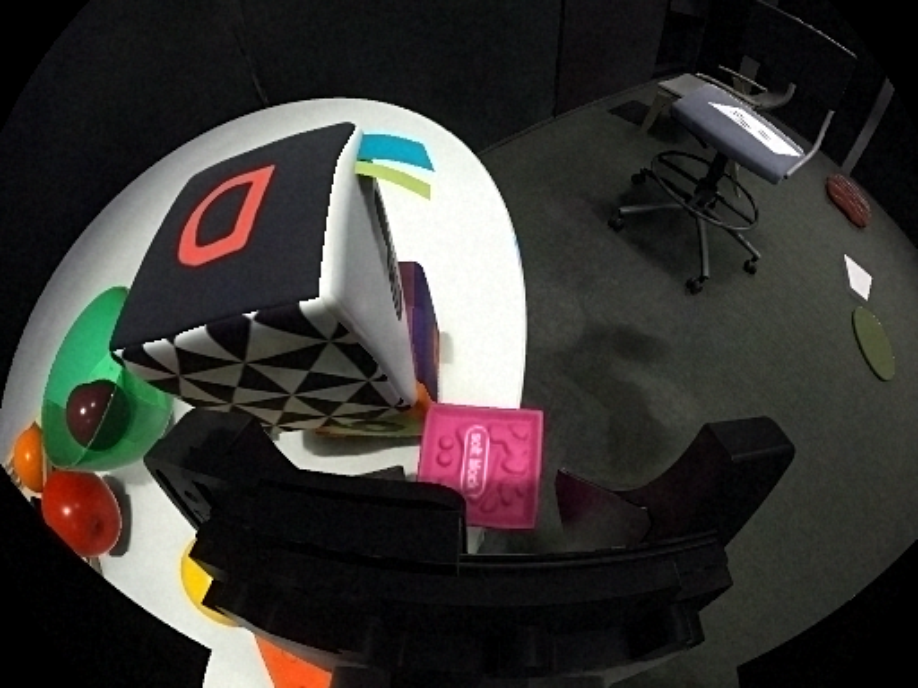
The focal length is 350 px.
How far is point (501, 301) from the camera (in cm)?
24.7
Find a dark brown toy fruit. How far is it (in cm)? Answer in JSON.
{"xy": [81, 409], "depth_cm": 12.0}
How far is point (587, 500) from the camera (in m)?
0.107
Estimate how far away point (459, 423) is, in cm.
15.5
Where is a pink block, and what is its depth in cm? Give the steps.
Pixel: (510, 438)
Endpoints: (419, 461), (540, 471)
Apparent size = √((540 − 419)² + (471 − 461)²) = 121 px
Actual size ≈ 5.3 cm
Distance = focal length × actual size / apparent size = 350 × 5.3 / 121 = 15.3 cm
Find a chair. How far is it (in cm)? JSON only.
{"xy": [692, 106], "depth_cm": 77.8}
